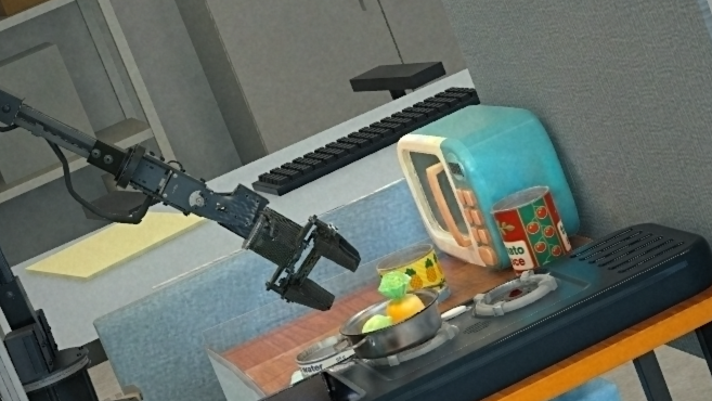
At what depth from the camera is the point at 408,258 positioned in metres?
2.269

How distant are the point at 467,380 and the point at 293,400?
0.203 m

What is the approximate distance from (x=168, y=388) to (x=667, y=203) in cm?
69.0

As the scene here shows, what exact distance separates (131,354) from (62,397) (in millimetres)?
357

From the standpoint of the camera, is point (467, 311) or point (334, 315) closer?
point (467, 311)

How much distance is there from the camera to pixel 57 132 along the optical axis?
205.8 cm

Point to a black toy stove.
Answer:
(406,399)

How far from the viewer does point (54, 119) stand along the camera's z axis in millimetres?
2063

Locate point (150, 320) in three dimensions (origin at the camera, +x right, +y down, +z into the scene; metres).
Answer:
(-0.240, 0.140, 2.429)

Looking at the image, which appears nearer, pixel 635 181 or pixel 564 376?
pixel 564 376

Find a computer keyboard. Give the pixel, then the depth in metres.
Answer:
(402, 123), 3.063 metres

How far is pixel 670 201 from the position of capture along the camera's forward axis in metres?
2.022

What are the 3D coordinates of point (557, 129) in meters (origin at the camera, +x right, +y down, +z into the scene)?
(0.217, -0.076, 2.234)

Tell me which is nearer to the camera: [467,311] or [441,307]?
[467,311]

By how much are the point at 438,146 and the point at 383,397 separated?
48.6 cm

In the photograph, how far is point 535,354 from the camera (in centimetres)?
188.5

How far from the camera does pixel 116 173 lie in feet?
6.746

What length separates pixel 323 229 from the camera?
2.074 metres

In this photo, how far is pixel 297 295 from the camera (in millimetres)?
2101

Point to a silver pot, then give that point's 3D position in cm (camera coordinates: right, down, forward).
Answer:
[378, 349], at (2.1, 13.8, 192.7)
